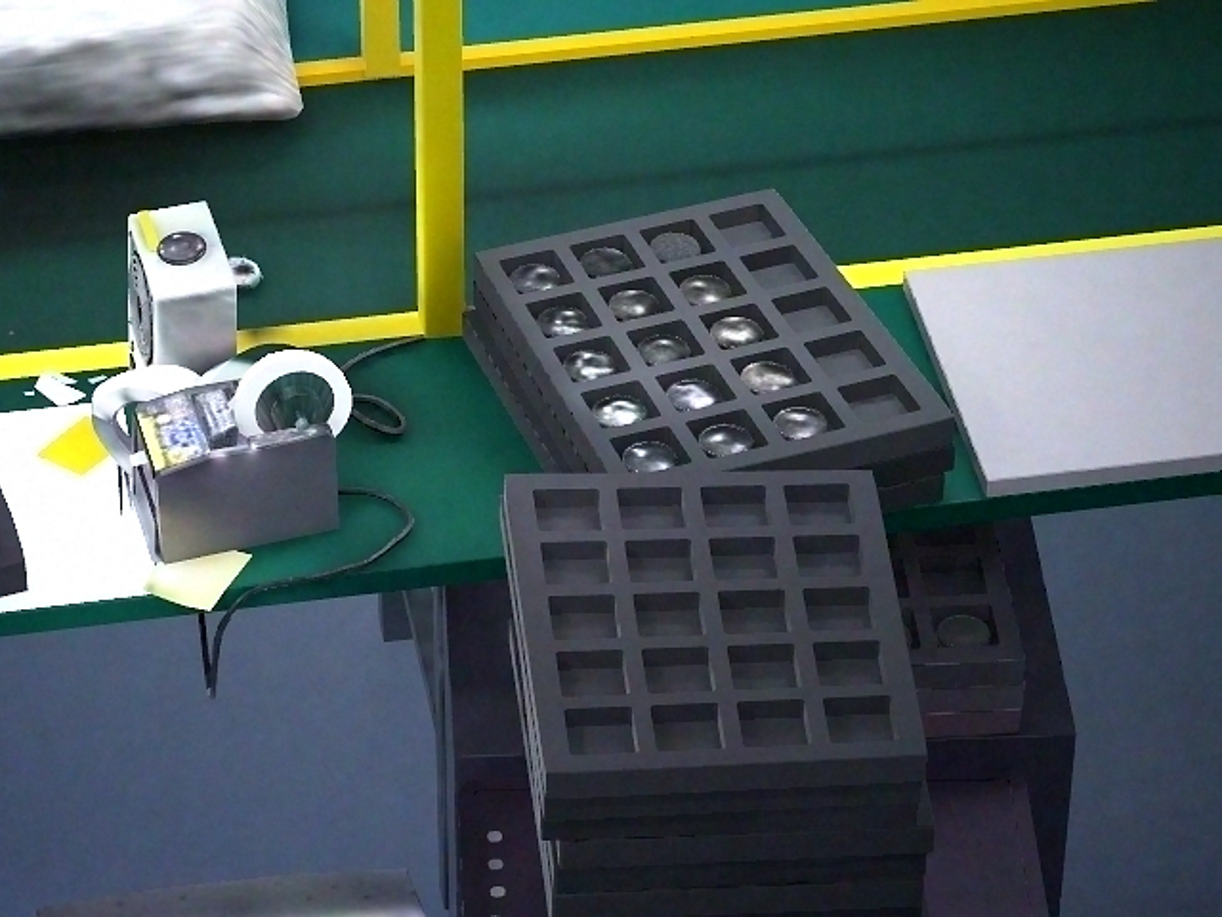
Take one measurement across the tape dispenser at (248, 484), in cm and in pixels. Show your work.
Real size ≈ 16.1 cm
Edges: (227, 380), (261, 544)
Apparent size = √((261 − 227)² + (544 − 380)²) = 167 px
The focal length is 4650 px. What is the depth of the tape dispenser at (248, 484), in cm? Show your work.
Depth = focal length × real size / apparent size = 4650 × 16.1 / 167 = 448.3 cm
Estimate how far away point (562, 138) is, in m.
5.020
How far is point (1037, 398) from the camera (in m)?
4.614
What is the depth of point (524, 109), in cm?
506.4
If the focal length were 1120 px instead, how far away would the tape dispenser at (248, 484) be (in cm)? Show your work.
Depth = focal length × real size / apparent size = 1120 × 16.1 / 167 = 108.0 cm
